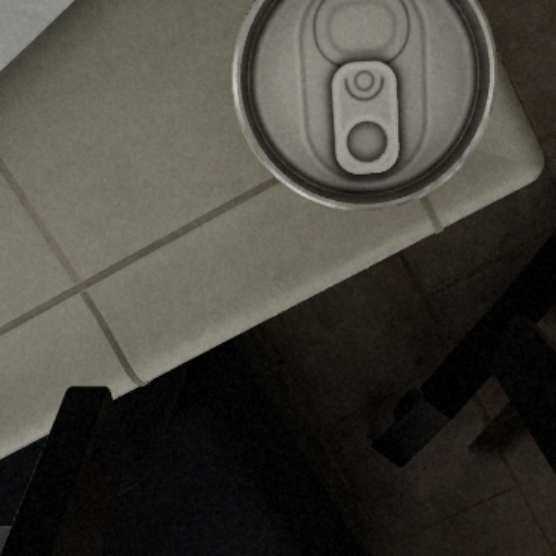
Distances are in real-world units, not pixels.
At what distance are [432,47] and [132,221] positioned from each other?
19.0 cm

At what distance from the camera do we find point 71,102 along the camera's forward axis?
0.291 meters

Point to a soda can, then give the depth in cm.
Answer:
(320,65), 14.4 cm

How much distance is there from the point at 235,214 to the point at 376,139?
15.7 centimetres

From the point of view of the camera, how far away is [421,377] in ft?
4.305

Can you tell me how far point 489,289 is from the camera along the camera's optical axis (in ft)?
4.122

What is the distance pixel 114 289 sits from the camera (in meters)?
0.312

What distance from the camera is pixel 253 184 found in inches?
11.60

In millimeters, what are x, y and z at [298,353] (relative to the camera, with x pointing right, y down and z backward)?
(40, 147, -1315)

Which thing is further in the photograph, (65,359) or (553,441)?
(553,441)

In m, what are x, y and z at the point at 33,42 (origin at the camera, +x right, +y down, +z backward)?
(-0.101, -0.098, -0.285)

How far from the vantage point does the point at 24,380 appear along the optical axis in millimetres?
325

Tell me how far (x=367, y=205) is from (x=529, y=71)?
113.9 cm

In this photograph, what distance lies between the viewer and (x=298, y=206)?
296mm

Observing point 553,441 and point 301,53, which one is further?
point 553,441

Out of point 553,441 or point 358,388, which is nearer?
point 553,441

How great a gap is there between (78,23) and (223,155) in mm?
79

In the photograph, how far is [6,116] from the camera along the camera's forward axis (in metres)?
0.294
